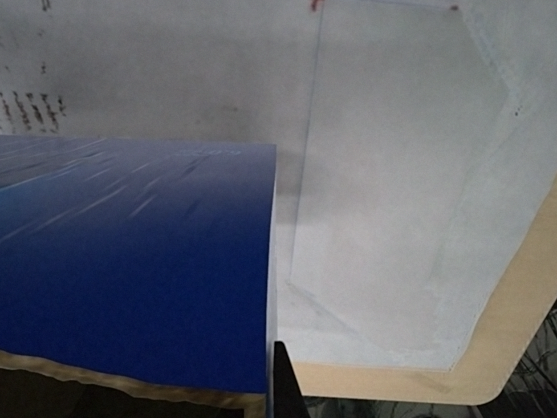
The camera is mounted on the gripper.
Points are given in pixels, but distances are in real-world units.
How long would a straight line from the spot at (75, 224) to the spot at (61, 384) be? Roughly is fine. Don't use digits. -> four inches
Depth of the spot at (61, 384) from the viewer? Roughly is fine. Don't use digits. -> five inches
Does the spot at (123, 250) appear deeper in the image than the spot at (247, 392)? Answer yes or no. -> yes
Estimate, in the real 3D scene, the distance from the spot at (247, 392) to the spot at (123, 250). Roughly is fine. Don't use digits. -> two inches
I'd like the distance from the camera to the spot at (19, 254). Roughly is fine. Don't use digits. -> three inches
Answer this for the image: the spot at (75, 224) closer to the camera than the spot at (121, 414)? Answer yes or no. -> yes
Is the spot at (209, 189) out past 8 inches from the camera? Answer yes or no. -> no
